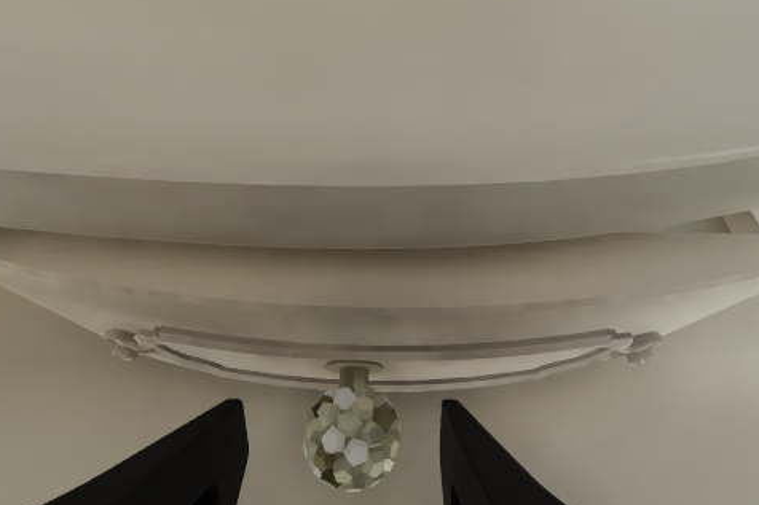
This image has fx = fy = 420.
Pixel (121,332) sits 2.4 in from the gripper's fingertips.
